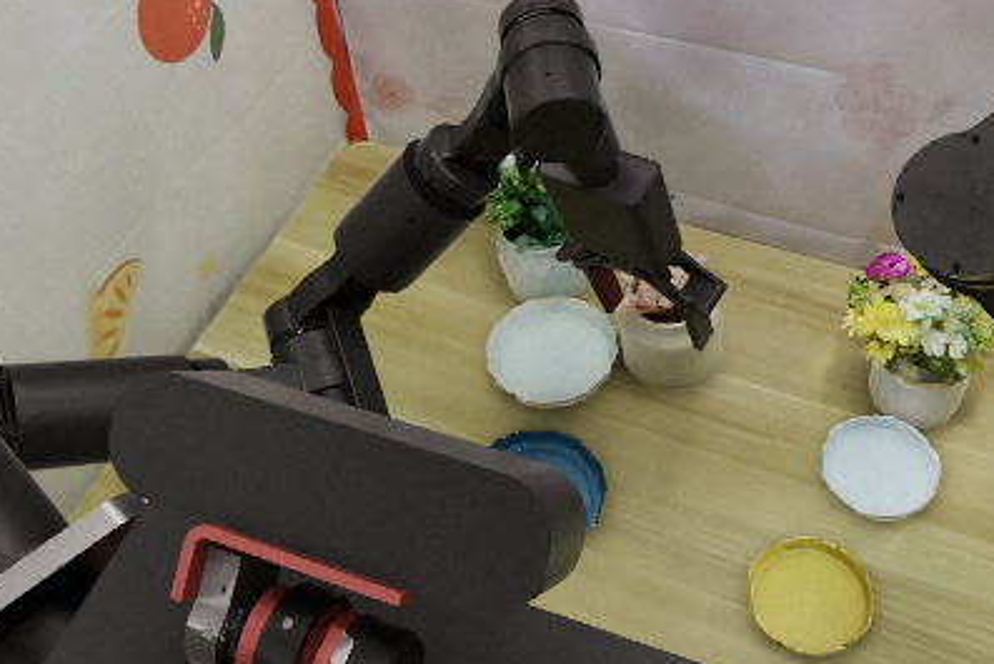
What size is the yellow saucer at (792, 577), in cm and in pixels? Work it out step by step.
Real size ≈ 10.7 cm
Edges: (765, 551), (855, 641)
Size in the image = √((855 - 765)² + (641 - 551)²) = 127 px
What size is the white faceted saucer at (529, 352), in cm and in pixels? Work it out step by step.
Real size ≈ 13.8 cm
Edges: (485, 360), (615, 344)
Size in the image = √((615 - 485)² + (360 - 344)²) = 131 px
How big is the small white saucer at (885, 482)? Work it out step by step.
Real size ≈ 10.8 cm
Edges: (826, 441), (933, 494)
Size in the image = √((933 - 826)² + (494 - 441)²) = 119 px
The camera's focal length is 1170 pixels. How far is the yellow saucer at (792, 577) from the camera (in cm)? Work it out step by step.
Distance from the camera = focal length · real size / size in the image = 1170 · 10.7 / 127 = 98.6 cm
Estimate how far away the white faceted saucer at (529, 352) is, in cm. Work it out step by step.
Distance from the camera = focal length · real size / size in the image = 1170 · 13.8 / 131 = 123.3 cm
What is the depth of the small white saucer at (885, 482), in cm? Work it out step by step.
Distance from the camera = focal length · real size / size in the image = 1170 · 10.8 / 119 = 106.2 cm
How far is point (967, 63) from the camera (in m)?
1.052
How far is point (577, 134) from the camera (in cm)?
72.4
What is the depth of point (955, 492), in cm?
109.2
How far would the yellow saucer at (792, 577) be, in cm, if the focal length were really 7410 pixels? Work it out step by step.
Distance from the camera = focal length · real size / size in the image = 7410 · 10.7 / 127 = 624.3 cm
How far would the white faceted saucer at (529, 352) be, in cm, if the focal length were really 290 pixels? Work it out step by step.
Distance from the camera = focal length · real size / size in the image = 290 · 13.8 / 131 = 30.5 cm
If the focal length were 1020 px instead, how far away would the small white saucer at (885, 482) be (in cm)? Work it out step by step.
Distance from the camera = focal length · real size / size in the image = 1020 · 10.8 / 119 = 92.6 cm
